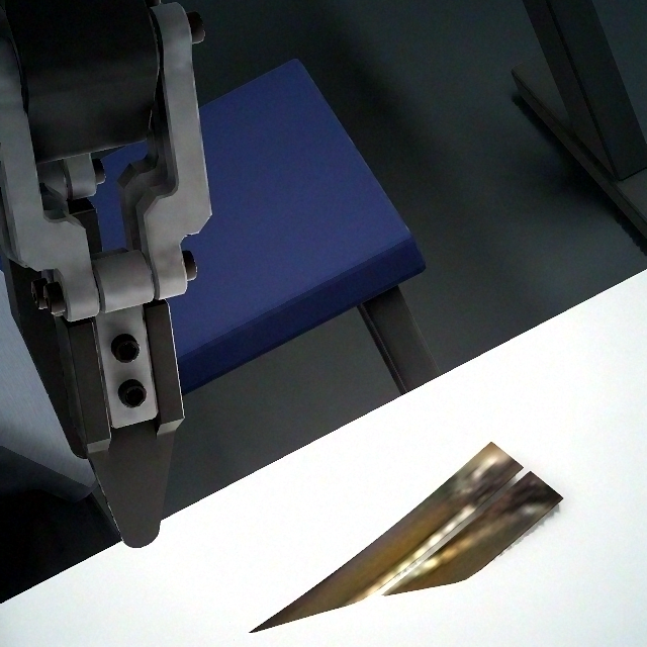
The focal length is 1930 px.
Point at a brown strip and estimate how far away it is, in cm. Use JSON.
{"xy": [434, 528], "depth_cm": 48.2}
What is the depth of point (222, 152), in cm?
132.6
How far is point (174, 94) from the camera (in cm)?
34.4
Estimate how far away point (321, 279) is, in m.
1.147
